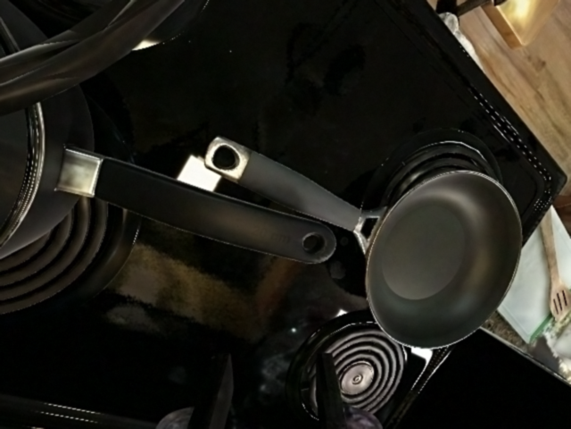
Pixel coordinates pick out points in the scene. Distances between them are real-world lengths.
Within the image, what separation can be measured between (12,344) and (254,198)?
261 millimetres

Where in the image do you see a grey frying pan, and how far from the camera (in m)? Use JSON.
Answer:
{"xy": [440, 240], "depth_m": 0.347}

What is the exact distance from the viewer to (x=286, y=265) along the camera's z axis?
1.036ft

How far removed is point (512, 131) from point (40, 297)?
1.814 feet

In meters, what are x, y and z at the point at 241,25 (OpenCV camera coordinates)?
(-0.040, -0.171, 0.247)

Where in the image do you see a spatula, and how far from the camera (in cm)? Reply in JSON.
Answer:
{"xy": [555, 298], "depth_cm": 54.7}

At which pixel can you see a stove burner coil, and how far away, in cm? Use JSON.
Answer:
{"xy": [355, 374], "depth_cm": 36.6}

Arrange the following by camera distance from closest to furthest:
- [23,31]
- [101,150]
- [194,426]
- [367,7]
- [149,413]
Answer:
[194,426]
[23,31]
[101,150]
[367,7]
[149,413]

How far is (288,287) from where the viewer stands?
0.32 meters

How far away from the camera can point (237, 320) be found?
1.029 ft

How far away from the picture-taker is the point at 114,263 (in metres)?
0.26

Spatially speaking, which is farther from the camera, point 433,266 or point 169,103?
point 433,266

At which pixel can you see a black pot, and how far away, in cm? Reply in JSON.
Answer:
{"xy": [54, 196], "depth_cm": 17.2}

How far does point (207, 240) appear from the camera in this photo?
0.928ft

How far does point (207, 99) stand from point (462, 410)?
552 millimetres

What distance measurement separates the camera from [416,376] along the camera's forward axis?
423 millimetres

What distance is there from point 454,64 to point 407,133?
9.1 cm

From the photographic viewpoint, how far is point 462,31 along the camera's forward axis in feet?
4.34

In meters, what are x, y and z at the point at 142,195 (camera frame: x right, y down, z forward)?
(-0.091, -0.012, 0.175)

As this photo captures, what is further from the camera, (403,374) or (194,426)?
(403,374)

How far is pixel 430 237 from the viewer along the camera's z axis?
342 millimetres
